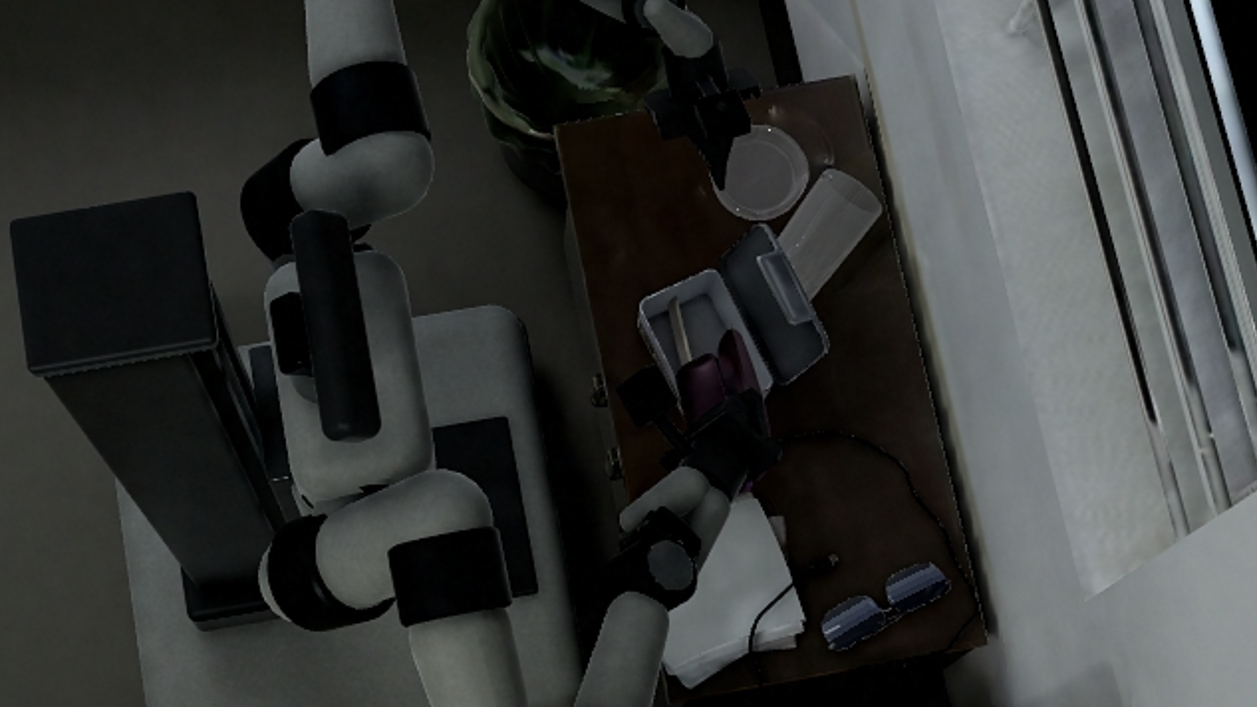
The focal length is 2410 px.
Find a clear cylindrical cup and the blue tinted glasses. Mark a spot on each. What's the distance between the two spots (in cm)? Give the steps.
Clear cylindrical cup: pixel (823, 249), depth ≈ 237.5 cm
Blue tinted glasses: pixel (918, 592), depth ≈ 233.7 cm
Difference across the image ≈ 34.6 cm
Depth difference = 237.5 - 233.7 = 3.8 cm
Total distance = √(difference across the image² + depth difference²) = √(34.6² + 3.8²) = 34.8 cm
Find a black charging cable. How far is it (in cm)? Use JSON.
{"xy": [819, 565], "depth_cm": 234.9}
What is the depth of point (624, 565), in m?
2.017
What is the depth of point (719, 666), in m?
2.329
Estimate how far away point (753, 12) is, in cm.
297.8
